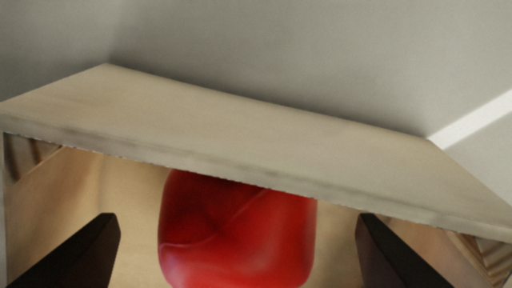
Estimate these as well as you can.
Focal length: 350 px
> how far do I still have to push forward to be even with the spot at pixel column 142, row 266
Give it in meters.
Moving straight along its axis, the tool tip reaches the level of the spot at pixel column 142, row 266 after 0.03 m.
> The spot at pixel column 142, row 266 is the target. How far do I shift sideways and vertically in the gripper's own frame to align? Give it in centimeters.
To line the gripper up with the spot at pixel column 142, row 266 in its own frame, it should move 5 cm to the left and 5 cm down.
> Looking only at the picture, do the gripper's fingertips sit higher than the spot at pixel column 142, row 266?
Yes.
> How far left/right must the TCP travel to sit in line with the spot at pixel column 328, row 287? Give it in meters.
For the fingers to line up with the spot at pixel column 328, row 287, the hand should shift 0.04 m to the right.
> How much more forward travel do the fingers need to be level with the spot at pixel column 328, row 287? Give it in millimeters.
The along-axis distance from the fingertips to the spot at pixel column 328, row 287 works out to 25 mm.
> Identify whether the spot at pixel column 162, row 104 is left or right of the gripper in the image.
In the photo, the spot at pixel column 162, row 104 is found to the left of the gripper.
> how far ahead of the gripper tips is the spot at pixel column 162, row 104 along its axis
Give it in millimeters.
The approach depth from the fingertips to the spot at pixel column 162, row 104 is about 13 mm.
